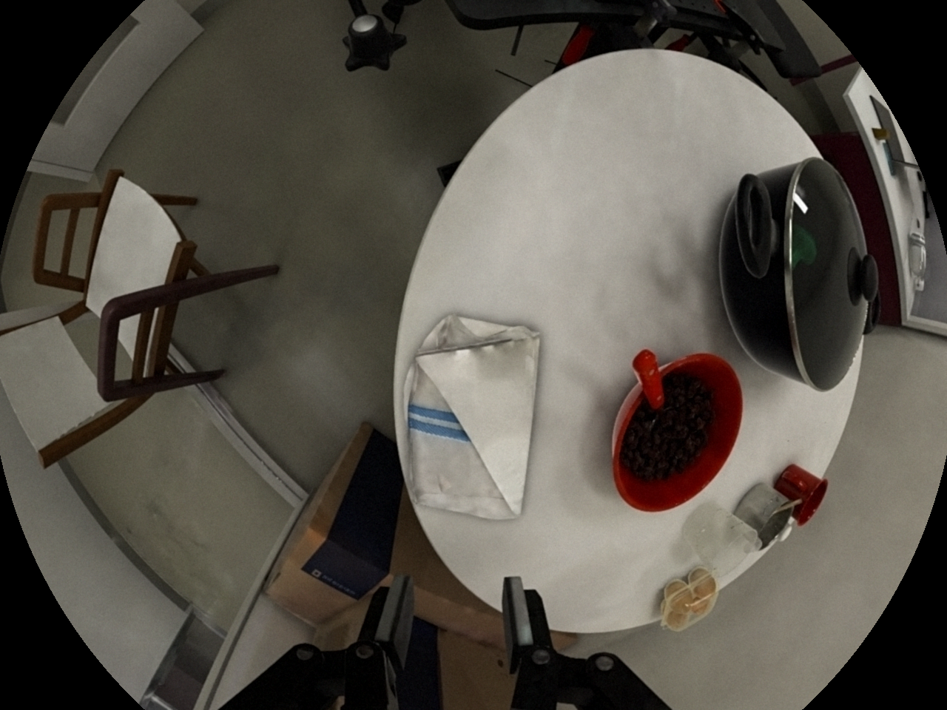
Q1. Is the breadth of the white towel located at (487, 463) smaller than 0.2 m?
A1. yes

Q2. Which sits further from the lens, the black pot located at (755, 255) or the white towel located at (487, 463)?
A2. Probably the white towel.

Q3. how far between the red bowl located at (726, 390) and the wooden chair located at (122, 289)
A3. They're about 1.251 m apart.

Q4. Give me the depth of the glass lid located at (821, 316).
A4. 0.176 m from the camera.

Q5. How far would I have to move to get from the clear measuring cup located at (715, 535) to the white towel located at (487, 463) in a straight line?
A5. Looks like 0.313 m.

